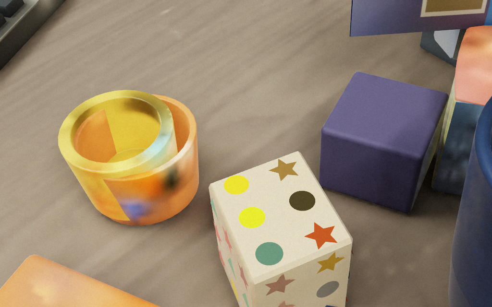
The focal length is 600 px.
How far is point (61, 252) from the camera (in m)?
0.27
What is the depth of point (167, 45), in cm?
37.1
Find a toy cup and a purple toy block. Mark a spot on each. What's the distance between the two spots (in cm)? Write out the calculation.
Toy cup: at (148, 136), depth: about 29.2 cm
Purple toy block: at (378, 115), depth: about 26.0 cm
Offset across the image: about 10.6 cm
Depth offset = 29.2 - 26.0 = 3.2 cm
Total distance = sqrt(offset across the image^2 + depth offset^2) = sqrt(10.6^2 + 3.2^2) = 11.1 cm
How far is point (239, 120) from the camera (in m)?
0.32
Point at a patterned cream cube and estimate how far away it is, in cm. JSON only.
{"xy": [281, 241], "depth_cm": 20.6}
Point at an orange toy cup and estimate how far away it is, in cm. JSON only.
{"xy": [138, 201], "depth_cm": 26.1}
